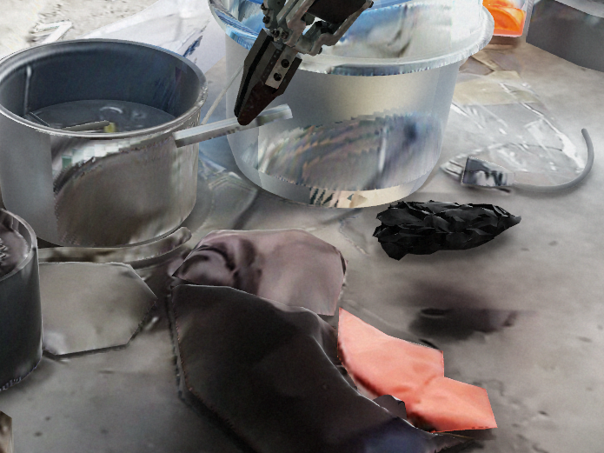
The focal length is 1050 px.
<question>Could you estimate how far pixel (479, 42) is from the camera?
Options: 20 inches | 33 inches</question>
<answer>33 inches</answer>
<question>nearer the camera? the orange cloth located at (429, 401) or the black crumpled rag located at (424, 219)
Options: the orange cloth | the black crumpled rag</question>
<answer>the orange cloth</answer>
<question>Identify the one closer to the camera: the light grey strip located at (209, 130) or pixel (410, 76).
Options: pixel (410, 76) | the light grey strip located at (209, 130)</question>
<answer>the light grey strip located at (209, 130)</answer>
